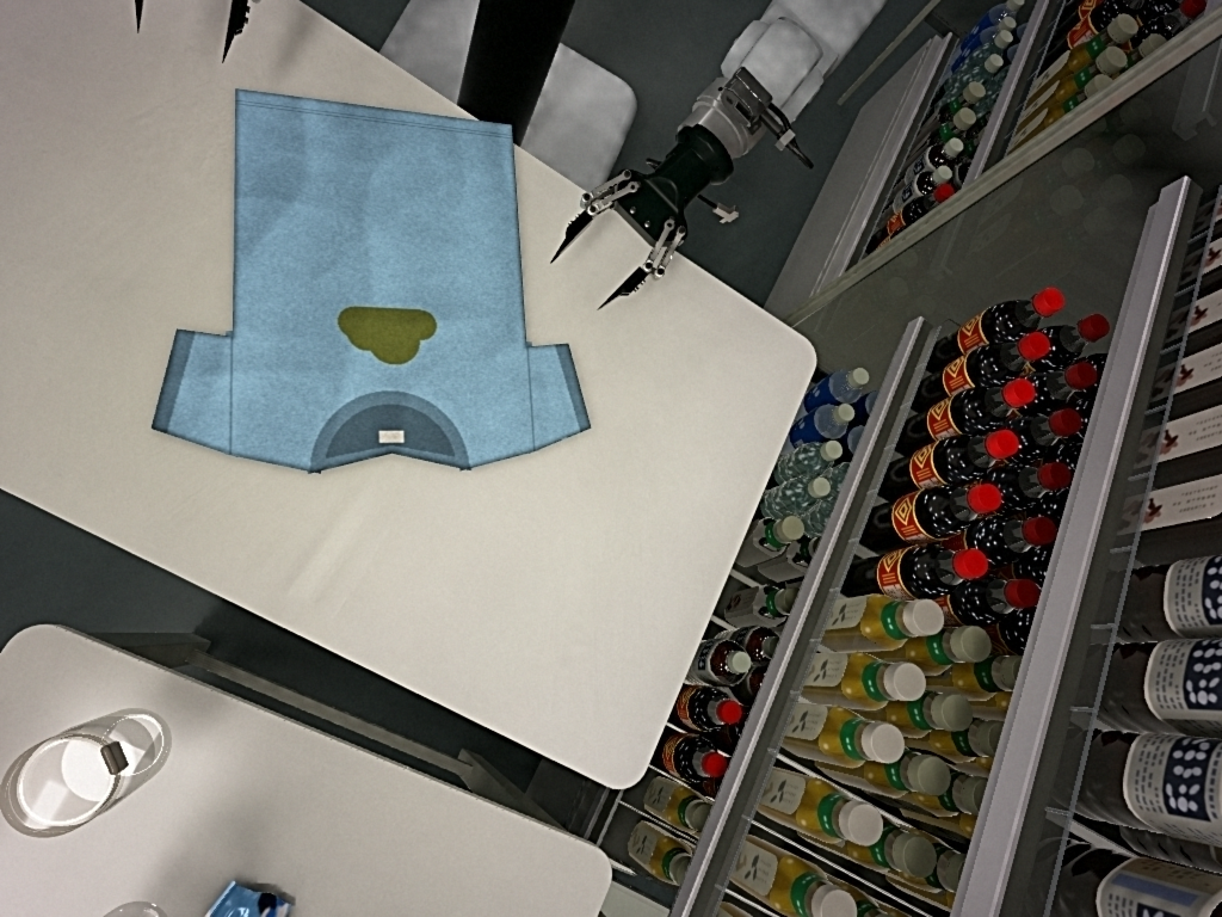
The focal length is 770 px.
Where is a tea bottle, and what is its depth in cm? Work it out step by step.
Position in the image: (895, 621)
Endpoints: (882, 594), (882, 650)
Apparent span = 650 - 594 = 56 px
Physical span ≈ 6.5 cm
Distance = focal length * physical span / apparent span = 770 * 6.5 / 56 = 89.4 cm
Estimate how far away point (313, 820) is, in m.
0.688
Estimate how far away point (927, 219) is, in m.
1.075
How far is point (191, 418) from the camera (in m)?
0.720
